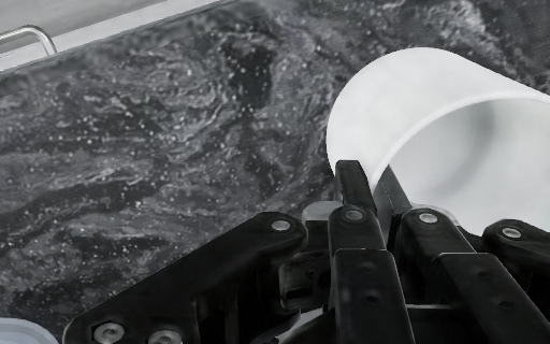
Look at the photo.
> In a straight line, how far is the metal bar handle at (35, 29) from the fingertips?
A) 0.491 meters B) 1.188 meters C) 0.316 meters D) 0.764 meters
C) 0.316 meters
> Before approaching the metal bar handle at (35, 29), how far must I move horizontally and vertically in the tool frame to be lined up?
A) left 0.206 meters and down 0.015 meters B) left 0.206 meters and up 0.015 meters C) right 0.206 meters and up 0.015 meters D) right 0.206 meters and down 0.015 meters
B) left 0.206 meters and up 0.015 meters
